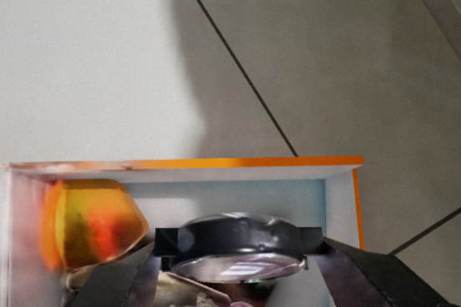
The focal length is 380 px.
Ignoring sideways offset, the orange yellow block is ahead of the fingertips along the approach axis by 9.1 cm.
Relative to the jaws, the side-to-side position of the orange yellow block is 6.9 cm to the left.
